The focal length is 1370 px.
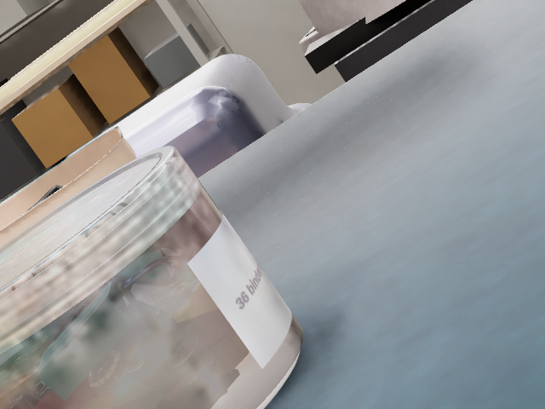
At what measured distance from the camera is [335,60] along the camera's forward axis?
937mm

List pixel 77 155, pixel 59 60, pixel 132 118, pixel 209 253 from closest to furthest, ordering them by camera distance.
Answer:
1. pixel 209 253
2. pixel 59 60
3. pixel 77 155
4. pixel 132 118

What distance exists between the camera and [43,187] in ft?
2.374

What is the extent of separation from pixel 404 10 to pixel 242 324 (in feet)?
1.892

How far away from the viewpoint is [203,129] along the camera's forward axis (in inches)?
39.08

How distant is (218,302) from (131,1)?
0.761 ft

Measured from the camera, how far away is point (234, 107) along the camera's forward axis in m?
1.000

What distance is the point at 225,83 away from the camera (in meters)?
1.028

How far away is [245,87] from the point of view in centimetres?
105.7

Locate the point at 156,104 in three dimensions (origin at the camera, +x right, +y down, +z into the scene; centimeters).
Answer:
(-9.4, -8.1, 110.5)

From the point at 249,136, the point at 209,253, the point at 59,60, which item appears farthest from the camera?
the point at 249,136

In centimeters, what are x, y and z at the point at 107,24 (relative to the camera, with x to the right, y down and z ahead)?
(-6.8, -7.5, 57.1)

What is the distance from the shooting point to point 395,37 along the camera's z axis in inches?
36.17

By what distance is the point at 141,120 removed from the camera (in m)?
1.055

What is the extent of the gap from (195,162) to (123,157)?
0.383 m

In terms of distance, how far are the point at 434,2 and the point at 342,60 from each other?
0.238 feet

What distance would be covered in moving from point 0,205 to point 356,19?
317 mm

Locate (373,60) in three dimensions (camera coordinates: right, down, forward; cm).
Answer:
(6.8, -9.7, 92.4)

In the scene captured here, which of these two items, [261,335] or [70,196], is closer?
[261,335]

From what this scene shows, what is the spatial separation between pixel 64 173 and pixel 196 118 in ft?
0.915

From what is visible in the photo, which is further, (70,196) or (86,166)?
(86,166)

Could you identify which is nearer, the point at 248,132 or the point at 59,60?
the point at 59,60

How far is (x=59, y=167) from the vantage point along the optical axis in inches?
28.48
